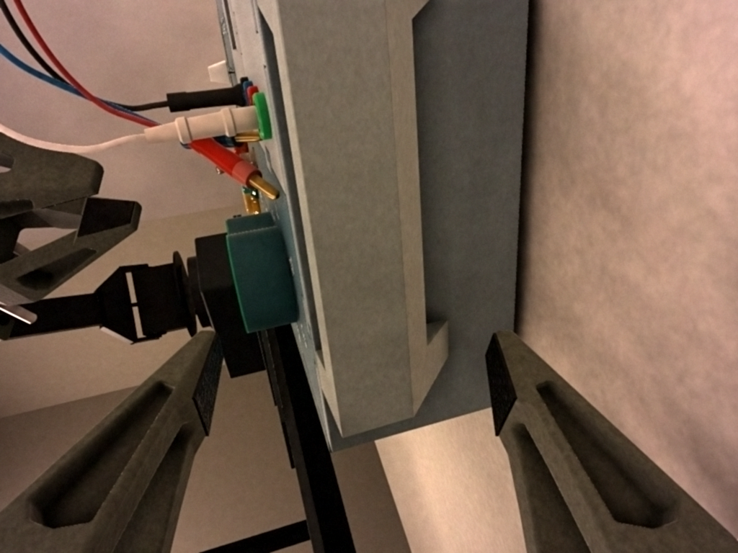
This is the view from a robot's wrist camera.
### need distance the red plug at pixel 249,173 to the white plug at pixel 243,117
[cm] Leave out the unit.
2.2

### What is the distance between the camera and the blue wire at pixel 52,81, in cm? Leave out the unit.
19.5

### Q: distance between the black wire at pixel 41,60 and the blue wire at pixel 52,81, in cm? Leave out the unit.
1.7

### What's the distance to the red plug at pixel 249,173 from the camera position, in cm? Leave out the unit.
17.3

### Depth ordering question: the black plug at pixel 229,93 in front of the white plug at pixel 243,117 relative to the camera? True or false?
false

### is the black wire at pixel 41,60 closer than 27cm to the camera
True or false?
true

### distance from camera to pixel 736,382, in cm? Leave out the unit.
11.0

